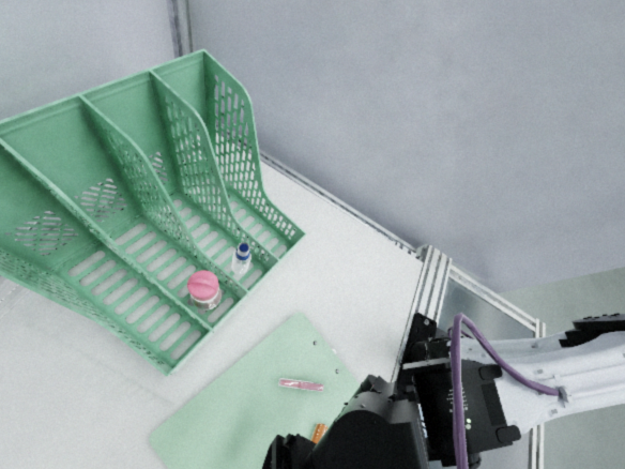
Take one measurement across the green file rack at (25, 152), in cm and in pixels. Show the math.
Real size: about 38.2 cm
Edge pixels: (69, 96), (168, 375)
Size in the image = sqrt((168 - 69)^2 + (375 - 96)^2) = 296 px
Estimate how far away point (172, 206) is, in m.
0.358
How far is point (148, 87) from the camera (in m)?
0.331
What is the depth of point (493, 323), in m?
0.805
